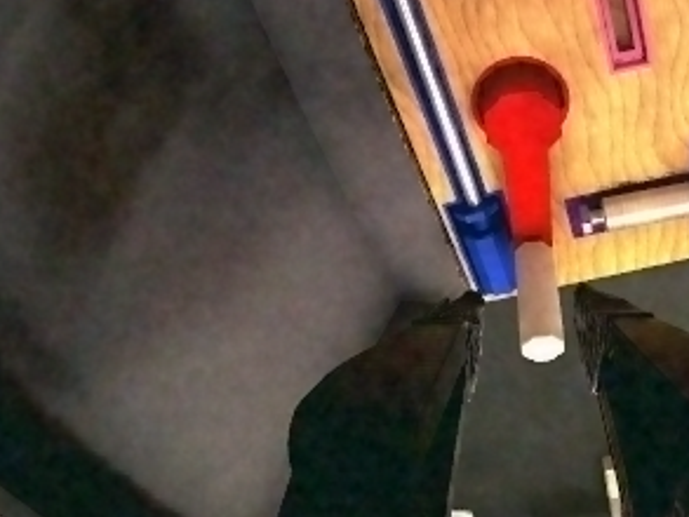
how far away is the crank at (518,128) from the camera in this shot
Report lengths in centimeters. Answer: 16.8 centimeters
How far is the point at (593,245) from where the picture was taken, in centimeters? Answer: 20.9 centimeters
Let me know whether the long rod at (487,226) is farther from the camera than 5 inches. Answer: yes
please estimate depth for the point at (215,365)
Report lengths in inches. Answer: 7.1 inches
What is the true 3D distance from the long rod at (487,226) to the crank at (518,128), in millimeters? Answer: 55 millimeters
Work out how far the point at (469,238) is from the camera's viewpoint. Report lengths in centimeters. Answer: 21.6 centimeters
